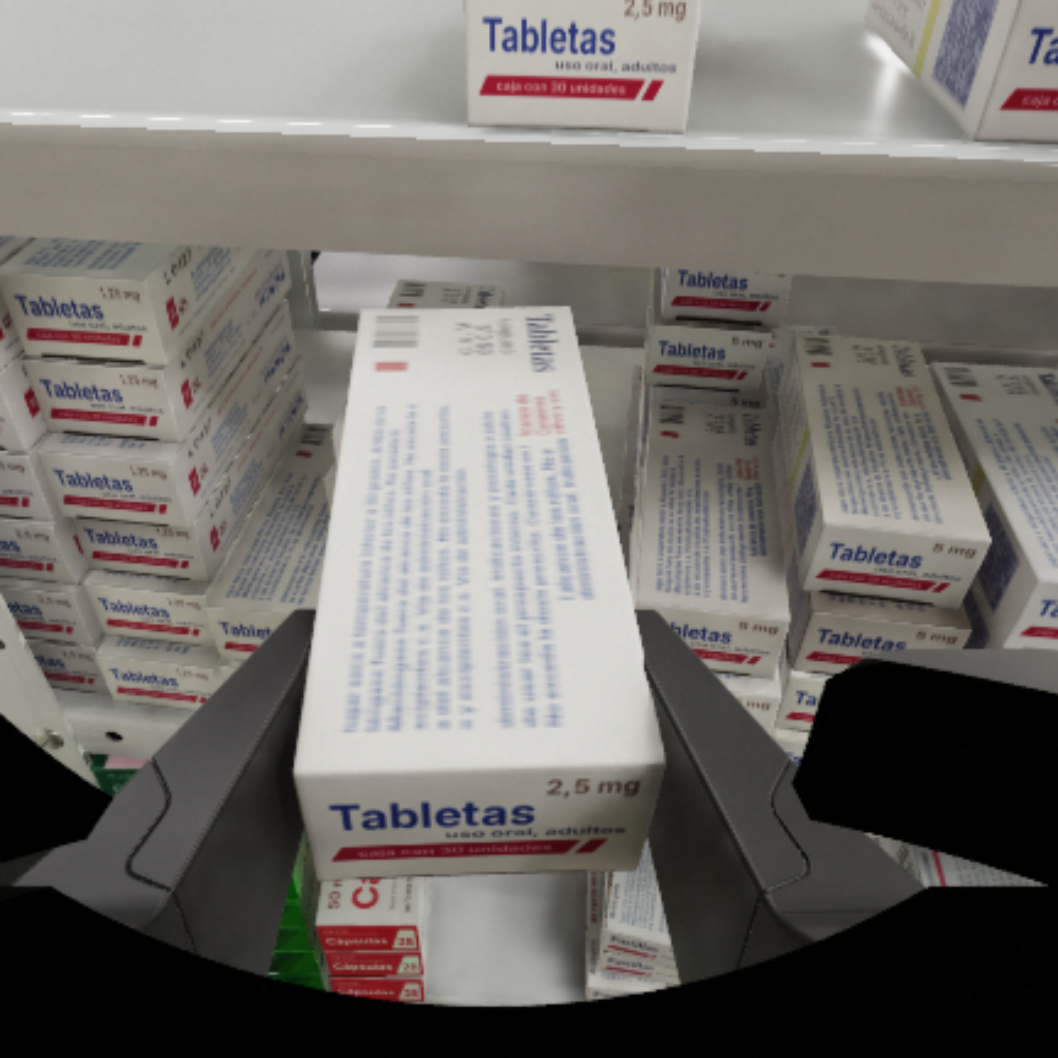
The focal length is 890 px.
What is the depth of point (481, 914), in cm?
47.4
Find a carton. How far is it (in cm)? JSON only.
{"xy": [432, 625], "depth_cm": 11.7}
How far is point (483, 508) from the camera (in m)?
0.134
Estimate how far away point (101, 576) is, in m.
0.298
